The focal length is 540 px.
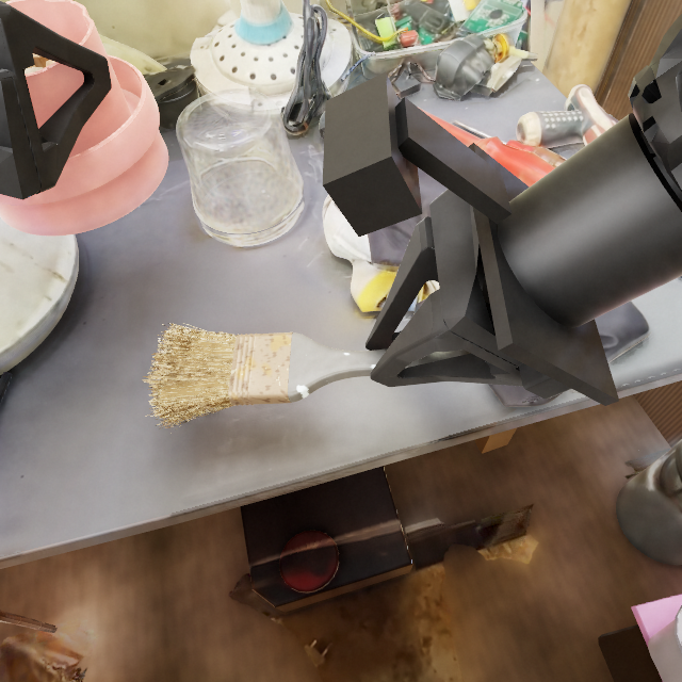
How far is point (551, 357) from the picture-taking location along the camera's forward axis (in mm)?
186

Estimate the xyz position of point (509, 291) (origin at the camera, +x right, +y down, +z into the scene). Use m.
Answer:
(0.059, -0.017, 0.188)

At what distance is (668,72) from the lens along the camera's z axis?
154mm

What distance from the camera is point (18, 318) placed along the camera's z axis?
0.362m

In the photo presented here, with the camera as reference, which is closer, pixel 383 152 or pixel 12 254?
pixel 383 152

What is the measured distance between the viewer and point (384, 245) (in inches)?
14.35

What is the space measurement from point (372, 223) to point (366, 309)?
21.5 centimetres

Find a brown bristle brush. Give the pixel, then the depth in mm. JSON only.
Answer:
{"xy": [271, 362], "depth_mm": 283}

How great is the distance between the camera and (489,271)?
0.193 metres

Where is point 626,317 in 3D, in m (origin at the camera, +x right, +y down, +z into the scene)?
(0.189, -0.016, 0.356)

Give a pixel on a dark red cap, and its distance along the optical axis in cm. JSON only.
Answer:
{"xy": [312, 558], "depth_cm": 66.0}

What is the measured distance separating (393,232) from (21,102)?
224 millimetres

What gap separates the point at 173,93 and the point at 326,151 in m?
0.426

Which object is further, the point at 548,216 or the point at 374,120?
the point at 548,216

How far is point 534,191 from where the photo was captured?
0.197m

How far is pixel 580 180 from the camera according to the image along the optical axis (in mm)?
179

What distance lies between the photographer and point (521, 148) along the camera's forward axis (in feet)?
1.519

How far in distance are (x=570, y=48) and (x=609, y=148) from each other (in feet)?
1.932

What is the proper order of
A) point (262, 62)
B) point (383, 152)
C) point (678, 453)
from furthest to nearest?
point (678, 453)
point (262, 62)
point (383, 152)
